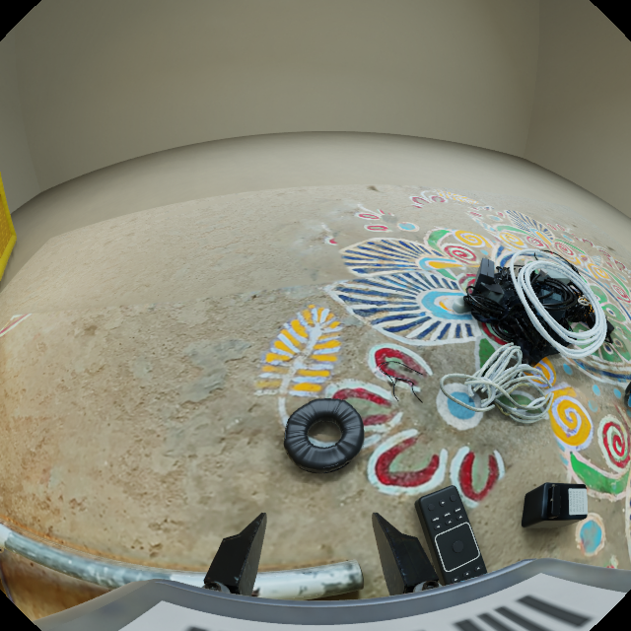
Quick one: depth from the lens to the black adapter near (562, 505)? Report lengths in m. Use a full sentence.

Measured from the camera, the black adapter near (562, 505) is 0.166 m away.

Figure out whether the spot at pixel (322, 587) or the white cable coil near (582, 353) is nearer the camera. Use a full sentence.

Comparing the white cable coil near (582, 353) with the spot at pixel (322, 587), the nearer to the camera is the spot at pixel (322, 587).

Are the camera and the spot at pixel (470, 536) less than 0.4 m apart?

Yep.

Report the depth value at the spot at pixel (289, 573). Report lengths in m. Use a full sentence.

In this image, the depth of the spot at pixel (289, 573) is roughly 0.166 m.

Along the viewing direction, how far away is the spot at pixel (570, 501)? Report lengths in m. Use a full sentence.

The camera depth at the spot at pixel (570, 501) is 0.165 m.

